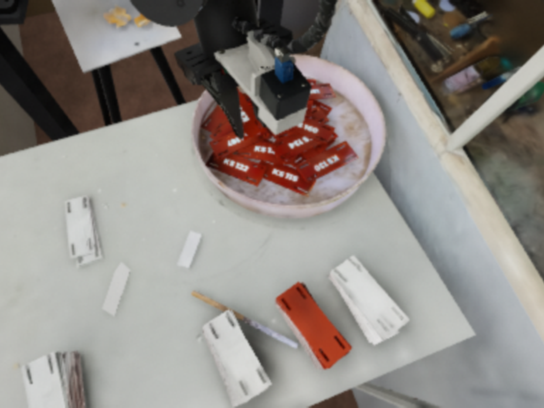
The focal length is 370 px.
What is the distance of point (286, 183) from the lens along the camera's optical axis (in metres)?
0.442

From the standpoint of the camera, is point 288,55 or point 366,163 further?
point 366,163

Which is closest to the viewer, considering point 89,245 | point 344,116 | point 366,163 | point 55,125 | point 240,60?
point 240,60

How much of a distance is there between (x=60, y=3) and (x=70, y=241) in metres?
0.419

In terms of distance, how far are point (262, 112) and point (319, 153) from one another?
16.9cm

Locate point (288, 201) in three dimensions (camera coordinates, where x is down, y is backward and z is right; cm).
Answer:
(-0.3, -43.4, 1.9)

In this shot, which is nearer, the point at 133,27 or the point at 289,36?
the point at 289,36

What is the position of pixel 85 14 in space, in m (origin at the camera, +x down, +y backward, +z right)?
(-0.302, -0.564, -0.297)

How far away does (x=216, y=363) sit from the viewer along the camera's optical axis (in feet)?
1.164

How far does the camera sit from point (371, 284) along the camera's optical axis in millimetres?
356

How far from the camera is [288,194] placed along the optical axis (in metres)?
0.438

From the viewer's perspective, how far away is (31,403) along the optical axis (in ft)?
0.915

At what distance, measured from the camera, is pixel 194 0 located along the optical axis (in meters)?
0.229

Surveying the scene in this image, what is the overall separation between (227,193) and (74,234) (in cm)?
18.1

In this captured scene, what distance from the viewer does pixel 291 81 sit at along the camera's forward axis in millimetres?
279

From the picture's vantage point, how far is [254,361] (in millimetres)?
326

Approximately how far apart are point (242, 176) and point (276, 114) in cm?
16.4

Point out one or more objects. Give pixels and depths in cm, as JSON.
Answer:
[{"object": "white slotted plate", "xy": [78, 233], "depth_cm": 40.3}, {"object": "yellow scraps", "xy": [119, 20], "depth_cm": 55.8}, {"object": "pink round bowl", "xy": [357, 121], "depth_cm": 49.3}]
